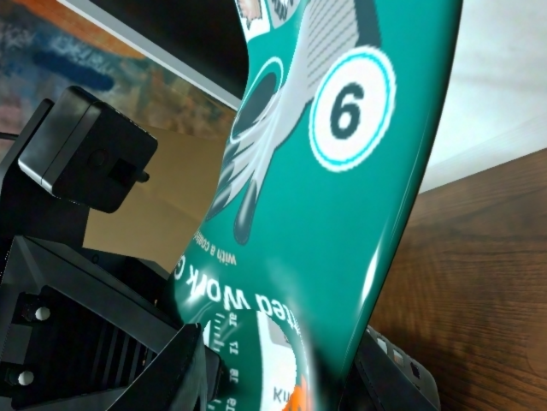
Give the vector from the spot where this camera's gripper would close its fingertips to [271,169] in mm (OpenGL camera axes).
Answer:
(0, 40, -4)

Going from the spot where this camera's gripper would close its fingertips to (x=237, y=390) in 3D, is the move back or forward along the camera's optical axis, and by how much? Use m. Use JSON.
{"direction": "forward", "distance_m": 0.041}

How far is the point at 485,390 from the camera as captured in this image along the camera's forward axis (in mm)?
420

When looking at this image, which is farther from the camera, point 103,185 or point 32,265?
point 103,185

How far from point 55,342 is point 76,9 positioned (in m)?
0.916

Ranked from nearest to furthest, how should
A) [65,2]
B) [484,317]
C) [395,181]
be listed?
[395,181]
[484,317]
[65,2]

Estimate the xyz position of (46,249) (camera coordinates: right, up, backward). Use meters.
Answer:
(-0.077, -0.015, -0.141)

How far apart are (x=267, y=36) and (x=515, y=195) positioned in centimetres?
50.7

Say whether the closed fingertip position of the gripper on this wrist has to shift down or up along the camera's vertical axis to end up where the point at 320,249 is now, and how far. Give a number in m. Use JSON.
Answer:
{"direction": "up", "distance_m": 0.024}

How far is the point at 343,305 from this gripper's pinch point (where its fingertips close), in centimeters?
3.5

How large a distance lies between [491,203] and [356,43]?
582 mm

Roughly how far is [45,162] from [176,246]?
2.358ft

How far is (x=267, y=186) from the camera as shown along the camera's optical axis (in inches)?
3.94

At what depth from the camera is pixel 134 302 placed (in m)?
0.140

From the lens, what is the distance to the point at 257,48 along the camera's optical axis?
0.155 meters

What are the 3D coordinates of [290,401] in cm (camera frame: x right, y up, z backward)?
(0.5, -5.8, -12.7)

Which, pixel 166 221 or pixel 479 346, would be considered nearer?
pixel 479 346

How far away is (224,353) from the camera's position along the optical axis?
0.442 feet

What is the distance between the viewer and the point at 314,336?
0.079m

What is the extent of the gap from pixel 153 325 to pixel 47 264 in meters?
0.041

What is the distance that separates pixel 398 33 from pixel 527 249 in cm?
49.2

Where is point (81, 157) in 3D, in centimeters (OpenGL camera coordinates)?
(-7.5, 1.8, -16.3)

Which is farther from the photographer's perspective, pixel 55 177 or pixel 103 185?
pixel 103 185

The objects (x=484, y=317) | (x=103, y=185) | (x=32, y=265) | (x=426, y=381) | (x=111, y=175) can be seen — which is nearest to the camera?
(x=32, y=265)

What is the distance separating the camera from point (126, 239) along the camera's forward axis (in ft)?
2.777

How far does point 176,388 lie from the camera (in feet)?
0.212

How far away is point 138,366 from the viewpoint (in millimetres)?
140
